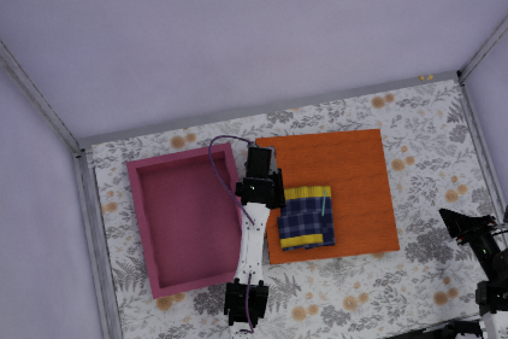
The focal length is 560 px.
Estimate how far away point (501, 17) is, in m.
1.513
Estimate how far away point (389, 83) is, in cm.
175.4
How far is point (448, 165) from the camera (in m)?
1.703
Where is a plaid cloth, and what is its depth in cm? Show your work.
Location: (301, 210)
Opposite edges: (302, 186), (308, 249)
Span in the image = sqrt((308 - 302)^2 + (249 - 186)^2) = 63 px
Actual span: about 17.5 cm
Distance from the camera = focal length * actual span / span in the image = 560 * 17.5 / 63 = 155.6 cm
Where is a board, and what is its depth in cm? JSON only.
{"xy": [360, 204], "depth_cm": 156.7}
